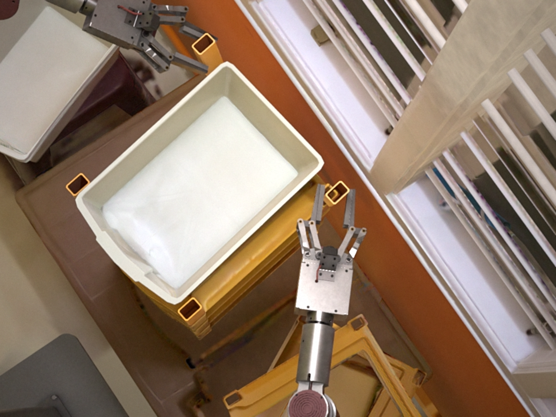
**Question:** Depth of the white bin at (170, 211) from the viewer?
**Answer:** Around 1.81 metres.

**Question:** Distance, the yellow post at (183, 312) to pixel (190, 223)?
**Answer:** Straight line: 0.16 metres.

**Question:** Which has the lower depth value, pixel (8, 55) or the yellow post at (183, 312)?
**Answer:** The yellow post at (183, 312), by the look of it.

**Question:** How far from the camera would you say pixel (239, 220) is?
**Answer:** 1.82 metres, roughly.

**Question:** Which one is less deep in the scene, pixel (195, 104) or pixel (92, 371)?
**Answer:** Looks like pixel (195, 104).

**Question:** Which one is less deep in the scene, pixel (47, 32) or pixel (144, 6)?
**Answer:** Pixel (144, 6) is closer to the camera.

**Question:** Work out how far pixel (8, 55) is from the white bin at (170, 211).
**Answer:** I'd say 0.71 metres.

